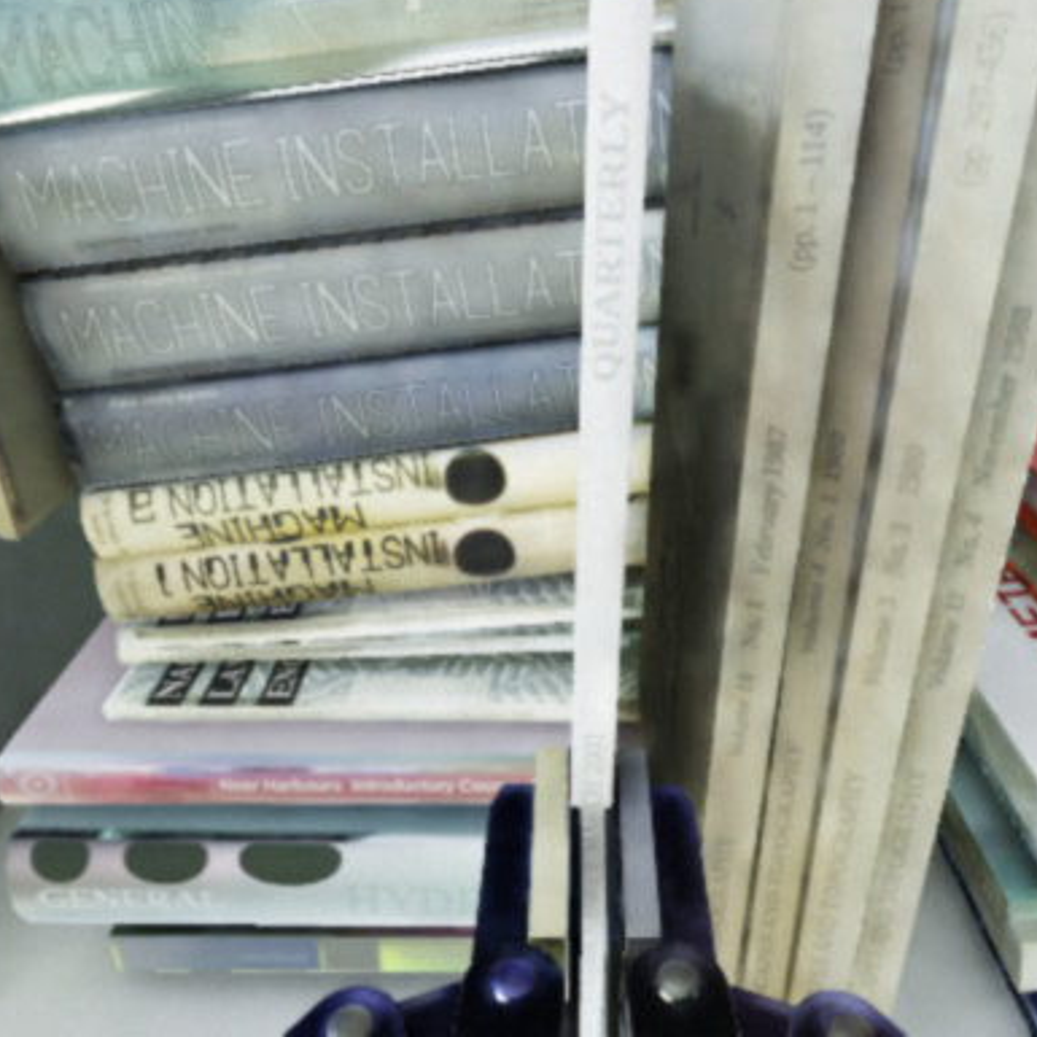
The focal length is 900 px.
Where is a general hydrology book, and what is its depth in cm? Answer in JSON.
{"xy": [65, 857], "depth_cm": 31.9}
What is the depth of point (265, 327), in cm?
30.6
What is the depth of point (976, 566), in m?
0.14
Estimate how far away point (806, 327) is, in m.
0.12
